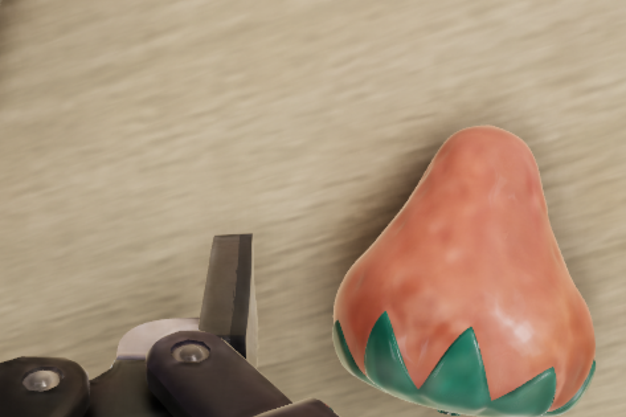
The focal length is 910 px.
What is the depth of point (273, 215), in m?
0.18
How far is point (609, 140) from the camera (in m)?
0.17
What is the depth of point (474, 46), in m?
0.17
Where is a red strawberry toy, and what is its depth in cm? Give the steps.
Pixel: (495, 301)
Endpoints: (332, 335), (560, 254)
Span in the image = sqrt((560 - 332)^2 + (335 - 254)^2) = 242 px
True span: about 4.1 cm
Depth = focal length * true span / span in the image = 910 * 4.1 / 242 = 15.4 cm
